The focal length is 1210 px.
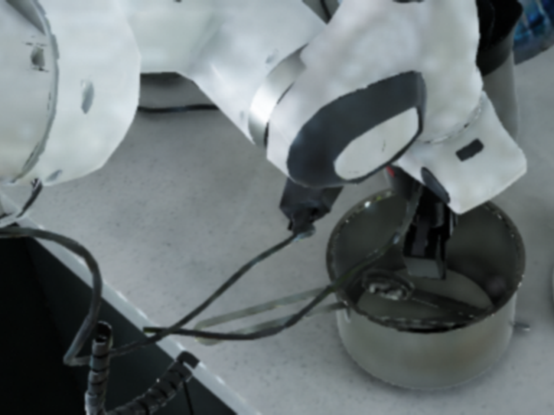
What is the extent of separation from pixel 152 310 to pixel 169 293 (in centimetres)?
2.6

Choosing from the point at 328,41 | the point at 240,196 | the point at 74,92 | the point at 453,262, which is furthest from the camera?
the point at 240,196

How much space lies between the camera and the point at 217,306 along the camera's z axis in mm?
1174

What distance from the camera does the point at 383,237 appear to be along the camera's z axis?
45.35 inches

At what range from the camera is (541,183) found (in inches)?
49.07

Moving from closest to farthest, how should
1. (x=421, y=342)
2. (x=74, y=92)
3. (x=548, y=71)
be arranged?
(x=74, y=92) → (x=421, y=342) → (x=548, y=71)

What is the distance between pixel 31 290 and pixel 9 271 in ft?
0.17

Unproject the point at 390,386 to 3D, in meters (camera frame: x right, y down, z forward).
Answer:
(0.102, 0.162, 1.092)

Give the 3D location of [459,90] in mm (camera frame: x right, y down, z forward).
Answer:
(129, -83, 855)

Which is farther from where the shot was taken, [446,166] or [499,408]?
[499,408]

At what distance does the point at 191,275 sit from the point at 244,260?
0.06 m

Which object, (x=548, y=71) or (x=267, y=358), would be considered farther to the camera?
(x=548, y=71)

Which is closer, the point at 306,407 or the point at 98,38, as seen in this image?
the point at 98,38

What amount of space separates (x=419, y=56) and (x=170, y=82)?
64.9 cm

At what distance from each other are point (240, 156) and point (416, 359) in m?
0.37

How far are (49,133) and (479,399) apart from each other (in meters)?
0.58

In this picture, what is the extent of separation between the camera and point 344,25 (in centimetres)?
79.2

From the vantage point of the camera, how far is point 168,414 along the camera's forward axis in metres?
1.38

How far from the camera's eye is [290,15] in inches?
32.82

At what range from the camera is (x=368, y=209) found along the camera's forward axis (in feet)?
3.65

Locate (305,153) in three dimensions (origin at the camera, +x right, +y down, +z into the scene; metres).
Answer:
(0.019, -0.036, 0.795)

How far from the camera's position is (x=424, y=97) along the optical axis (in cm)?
82.2

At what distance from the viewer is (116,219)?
126.6 cm
